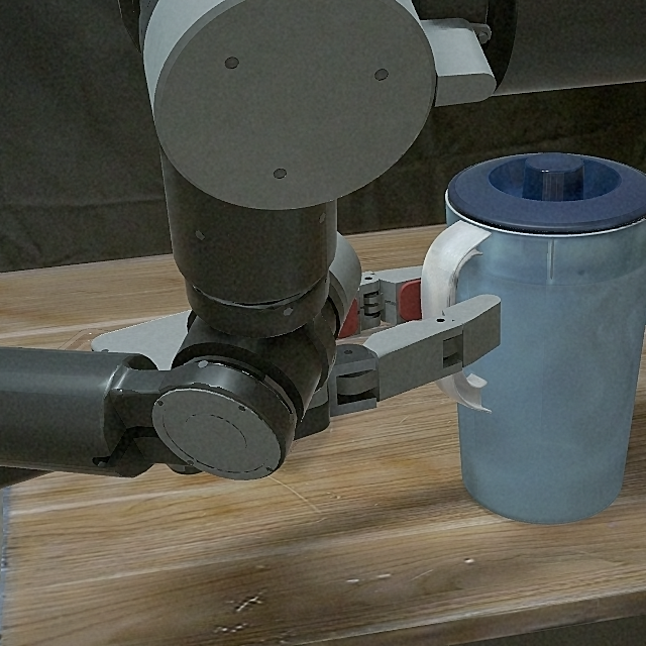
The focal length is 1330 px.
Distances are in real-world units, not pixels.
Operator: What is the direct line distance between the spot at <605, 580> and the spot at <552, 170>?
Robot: Approx. 312 mm
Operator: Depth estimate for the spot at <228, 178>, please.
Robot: Approx. 447 mm
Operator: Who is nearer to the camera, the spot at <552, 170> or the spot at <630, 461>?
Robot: The spot at <552, 170>
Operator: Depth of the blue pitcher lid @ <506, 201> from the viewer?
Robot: Approx. 967 mm
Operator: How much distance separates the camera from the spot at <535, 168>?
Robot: Approx. 987 mm
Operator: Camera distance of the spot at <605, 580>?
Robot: Approx. 1005 mm
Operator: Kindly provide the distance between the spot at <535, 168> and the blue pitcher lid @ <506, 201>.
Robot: Approx. 41 mm
